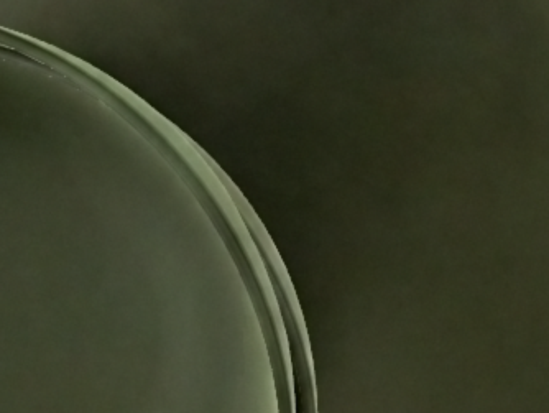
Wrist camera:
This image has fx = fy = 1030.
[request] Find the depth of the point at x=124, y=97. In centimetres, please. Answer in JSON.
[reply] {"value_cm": 19.3}
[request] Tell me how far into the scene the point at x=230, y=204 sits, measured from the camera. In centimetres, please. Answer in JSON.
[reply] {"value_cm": 20.5}
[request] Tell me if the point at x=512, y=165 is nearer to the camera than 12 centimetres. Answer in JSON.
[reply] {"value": false}
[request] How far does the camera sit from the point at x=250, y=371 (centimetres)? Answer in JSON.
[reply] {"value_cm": 24.5}
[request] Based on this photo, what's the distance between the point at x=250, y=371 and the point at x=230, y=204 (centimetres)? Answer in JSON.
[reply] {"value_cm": 5.6}
